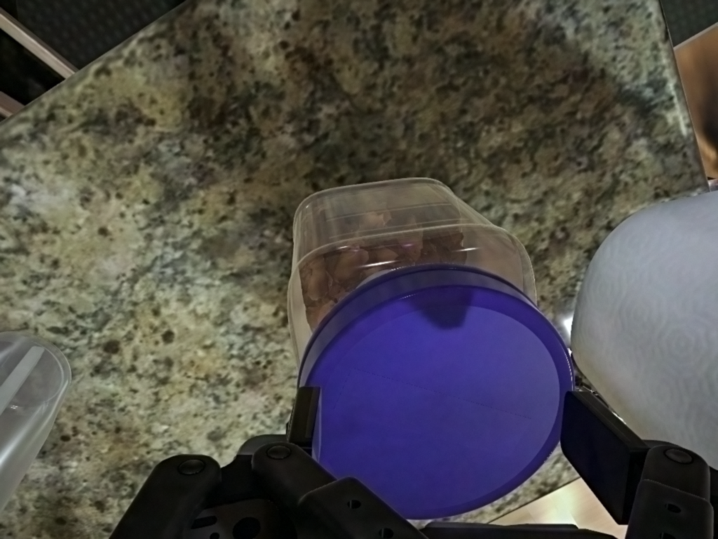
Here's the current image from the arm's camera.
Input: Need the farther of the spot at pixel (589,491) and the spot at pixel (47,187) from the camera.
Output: The spot at pixel (589,491).
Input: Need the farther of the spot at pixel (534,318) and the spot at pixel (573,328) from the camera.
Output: The spot at pixel (573,328).
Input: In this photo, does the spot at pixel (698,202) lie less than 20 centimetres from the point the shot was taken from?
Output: No.
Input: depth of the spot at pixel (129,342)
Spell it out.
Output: Thirty-five centimetres.
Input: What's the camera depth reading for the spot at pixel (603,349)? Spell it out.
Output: Thirty-five centimetres.
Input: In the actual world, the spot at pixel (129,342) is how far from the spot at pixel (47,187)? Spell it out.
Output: Twelve centimetres.
